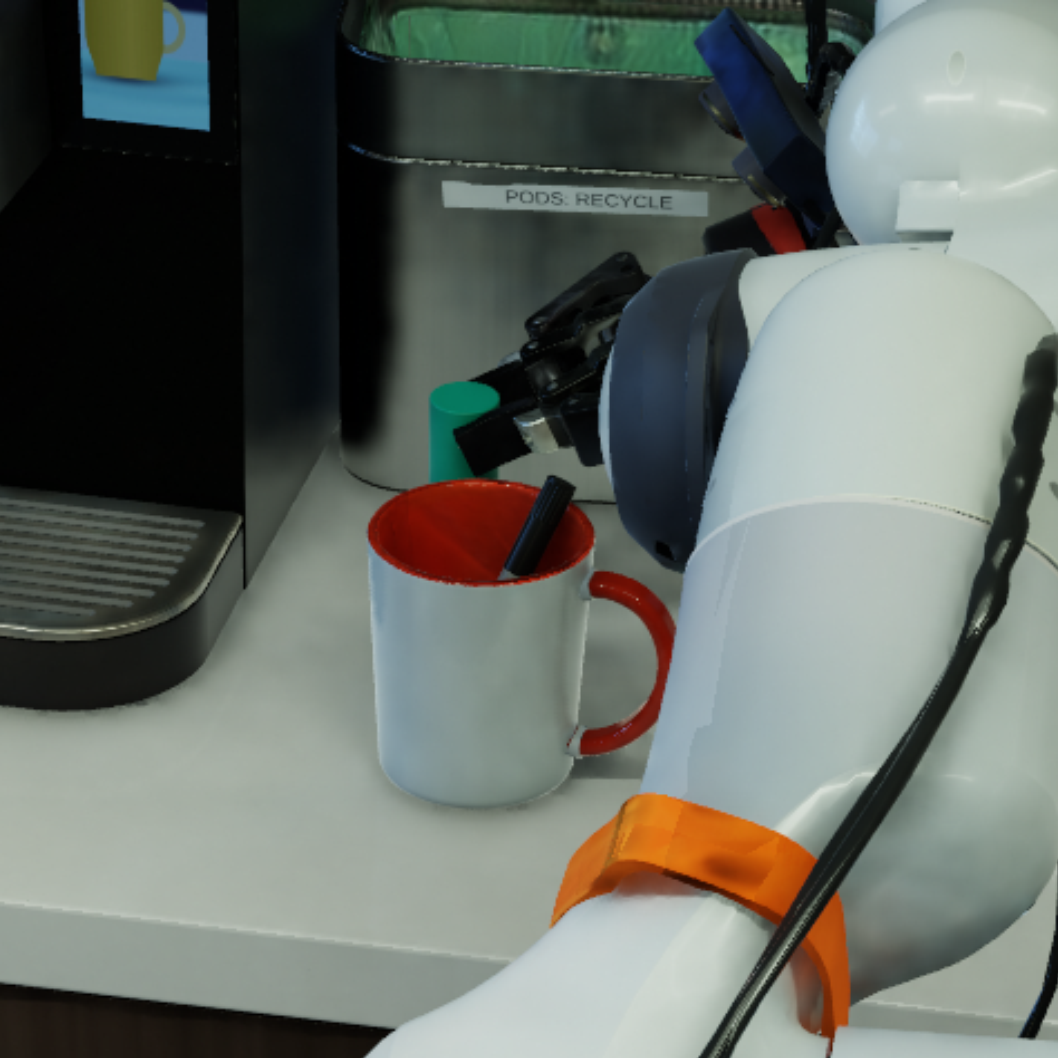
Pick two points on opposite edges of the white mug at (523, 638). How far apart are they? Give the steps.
Actual span ≈ 13.0 cm
Opposite edges: (515, 482), (532, 801)
Apparent span = √((532 − 515)² + (801 − 482)²) = 319 px
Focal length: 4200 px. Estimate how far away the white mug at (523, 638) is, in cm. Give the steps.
Distance from the camera = focal length × actual span ÷ apparent span = 4200 × 13.0 ÷ 319 = 171.2 cm
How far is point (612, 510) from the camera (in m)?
1.919
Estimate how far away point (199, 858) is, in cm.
165.4
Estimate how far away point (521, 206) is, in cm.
185.0
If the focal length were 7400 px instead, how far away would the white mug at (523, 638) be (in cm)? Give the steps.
Distance from the camera = focal length × actual span ÷ apparent span = 7400 × 13.0 ÷ 319 = 301.6 cm
